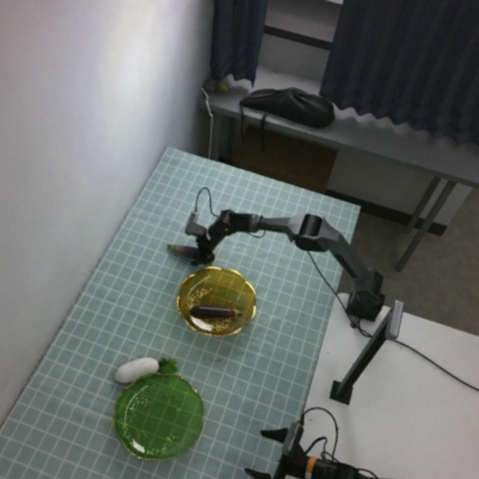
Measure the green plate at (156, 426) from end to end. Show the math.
Physical size ≈ 24.5 cm
Opposite edges: (114, 414), (203, 419)
Size in the image = √((203 - 114)² + (419 - 414)²) = 89 px
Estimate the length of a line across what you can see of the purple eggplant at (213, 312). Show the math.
Physical size ≈ 16.4 cm
Opposite edges: (189, 312), (242, 312)
Size in the image = 242 - 189 = 53 px
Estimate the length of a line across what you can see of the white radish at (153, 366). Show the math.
Physical size ≈ 18.0 cm
Opposite edges: (115, 374), (177, 362)
Size in the image = √((177 - 115)² + (374 - 362)²) = 63 px
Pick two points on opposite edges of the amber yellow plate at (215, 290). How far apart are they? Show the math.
Physical size ≈ 24.4 cm
Opposite edges: (178, 296), (255, 307)
Size in the image = √((255 - 178)² + (307 - 296)²) = 78 px
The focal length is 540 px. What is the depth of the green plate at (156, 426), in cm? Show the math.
Depth = focal length × physical size / size in the image = 540 × 24.5 / 89 = 148.7 cm
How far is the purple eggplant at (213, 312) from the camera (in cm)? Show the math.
Depth = focal length × physical size / size in the image = 540 × 16.4 / 53 = 167.1 cm
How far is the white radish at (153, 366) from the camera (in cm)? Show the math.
Depth = focal length × physical size / size in the image = 540 × 18.0 / 63 = 154.3 cm
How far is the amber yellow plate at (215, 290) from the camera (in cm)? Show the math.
Depth = focal length × physical size / size in the image = 540 × 24.4 / 78 = 168.9 cm
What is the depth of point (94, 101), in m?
1.417
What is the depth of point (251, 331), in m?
1.683
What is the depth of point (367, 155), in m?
2.206
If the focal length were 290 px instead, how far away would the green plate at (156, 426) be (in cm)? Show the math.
Depth = focal length × physical size / size in the image = 290 × 24.5 / 89 = 79.8 cm
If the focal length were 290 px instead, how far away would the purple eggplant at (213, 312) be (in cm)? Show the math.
Depth = focal length × physical size / size in the image = 290 × 16.4 / 53 = 89.7 cm
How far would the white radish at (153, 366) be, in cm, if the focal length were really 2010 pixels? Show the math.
Depth = focal length × physical size / size in the image = 2010 × 18.0 / 63 = 574.3 cm
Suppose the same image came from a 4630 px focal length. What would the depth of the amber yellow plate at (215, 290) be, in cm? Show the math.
Depth = focal length × physical size / size in the image = 4630 × 24.4 / 78 = 1448.4 cm
